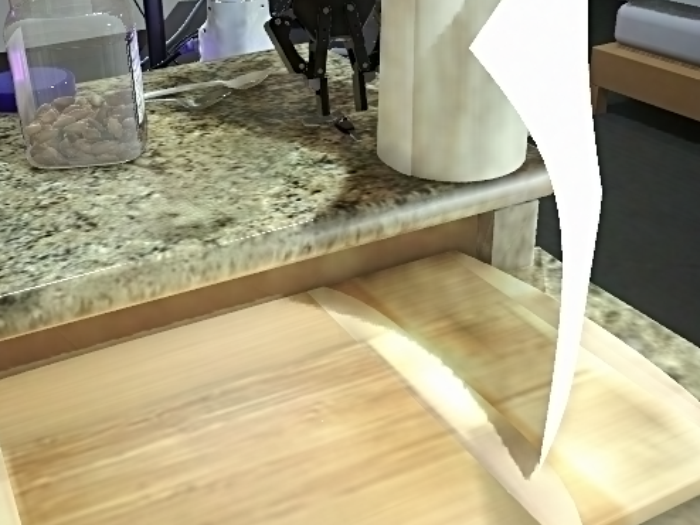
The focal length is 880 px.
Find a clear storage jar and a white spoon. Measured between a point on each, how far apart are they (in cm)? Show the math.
Clear storage jar: pixel (75, 41), depth: about 77.3 cm
White spoon: pixel (240, 82), depth: about 103.2 cm
Offset in the image plane: about 14.3 cm
Depth offset = 103.2 - 77.3 = 25.9 cm
Straight-line distance = sqrt(offset in the image plane^2 + depth offset^2) = sqrt(14.3^2 + 25.9^2) = 29.6 cm
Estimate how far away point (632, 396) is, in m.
0.62
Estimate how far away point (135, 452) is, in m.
0.60
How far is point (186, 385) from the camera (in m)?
0.66
